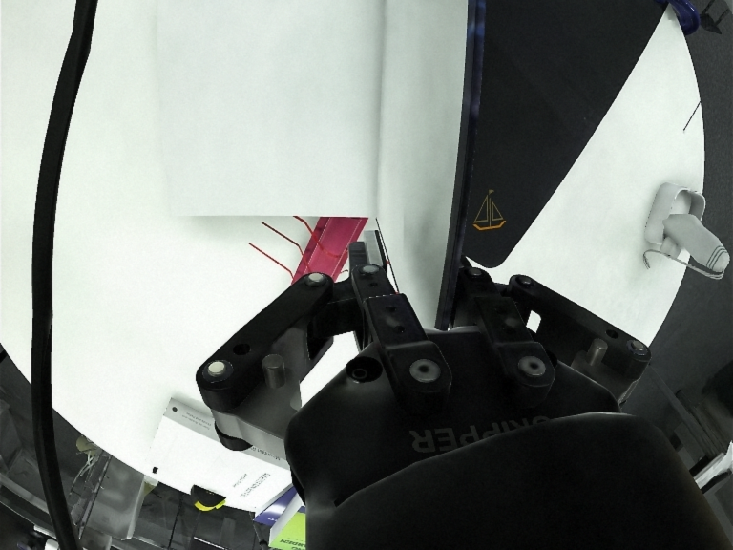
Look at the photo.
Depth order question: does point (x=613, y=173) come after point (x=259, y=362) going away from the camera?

Yes.

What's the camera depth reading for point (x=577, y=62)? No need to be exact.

29 cm.

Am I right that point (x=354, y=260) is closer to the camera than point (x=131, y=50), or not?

Yes.

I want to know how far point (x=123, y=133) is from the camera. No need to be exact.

30 cm.

